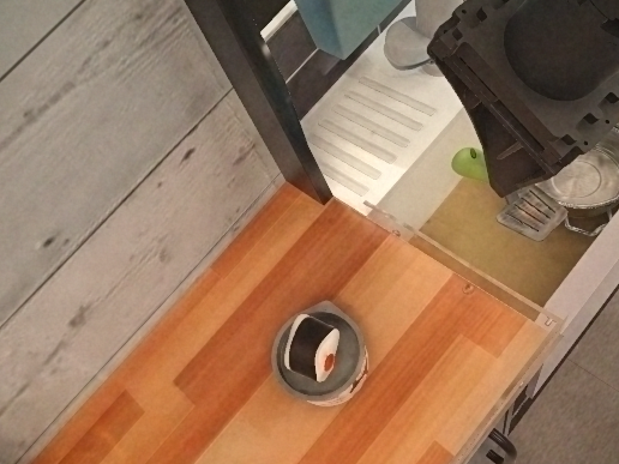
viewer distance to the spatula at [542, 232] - 0.37 m
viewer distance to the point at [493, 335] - 0.38 m
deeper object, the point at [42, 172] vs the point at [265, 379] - the point at [265, 379]
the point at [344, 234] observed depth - 0.44 m
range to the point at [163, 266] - 0.42 m
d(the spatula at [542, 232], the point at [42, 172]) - 0.31 m
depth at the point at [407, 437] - 0.36 m
